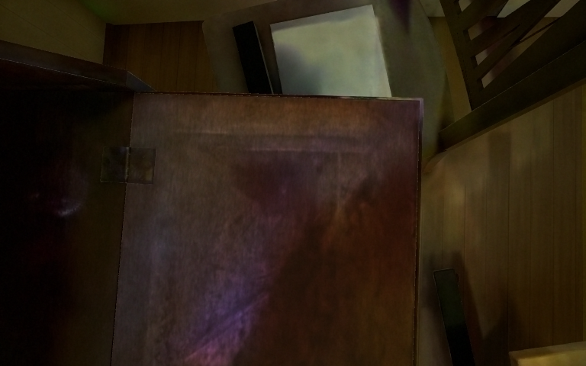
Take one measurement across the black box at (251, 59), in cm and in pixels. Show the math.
Real size ≈ 4.4 cm
Opposite edges: (241, 62), (263, 56)
Size in the image = sqrt((263 - 241)^2 + (62 - 56)^2) = 23 px
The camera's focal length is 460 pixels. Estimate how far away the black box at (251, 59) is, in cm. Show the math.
Depth = focal length * real size / size in the image = 460 * 4.4 / 23 = 88.0 cm
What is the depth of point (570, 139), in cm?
123.2
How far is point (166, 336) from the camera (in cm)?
50.6
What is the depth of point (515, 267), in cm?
122.0
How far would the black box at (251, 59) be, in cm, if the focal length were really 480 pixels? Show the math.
Depth = focal length * real size / size in the image = 480 * 4.4 / 23 = 91.8 cm
